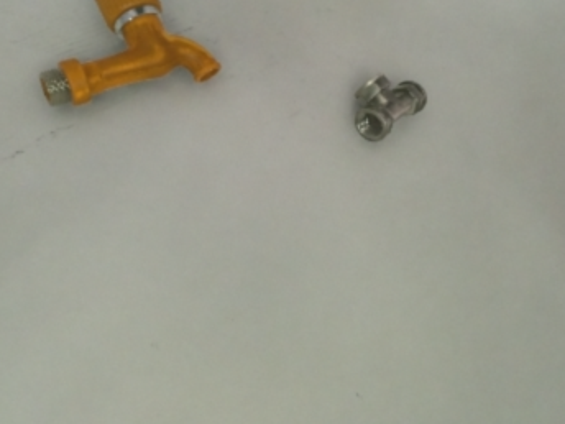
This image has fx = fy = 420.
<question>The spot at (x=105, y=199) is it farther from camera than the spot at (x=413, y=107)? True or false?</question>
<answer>false</answer>
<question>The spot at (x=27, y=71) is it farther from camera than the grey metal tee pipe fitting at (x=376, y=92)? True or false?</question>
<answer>false</answer>
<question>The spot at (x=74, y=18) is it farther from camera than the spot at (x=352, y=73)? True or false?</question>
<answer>false</answer>
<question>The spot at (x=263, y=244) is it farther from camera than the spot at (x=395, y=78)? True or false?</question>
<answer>false</answer>
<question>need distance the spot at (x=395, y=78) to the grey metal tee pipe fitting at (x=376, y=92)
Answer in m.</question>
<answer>about 0.06 metres</answer>
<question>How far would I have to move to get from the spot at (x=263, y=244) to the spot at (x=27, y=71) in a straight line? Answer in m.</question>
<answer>about 0.18 metres</answer>
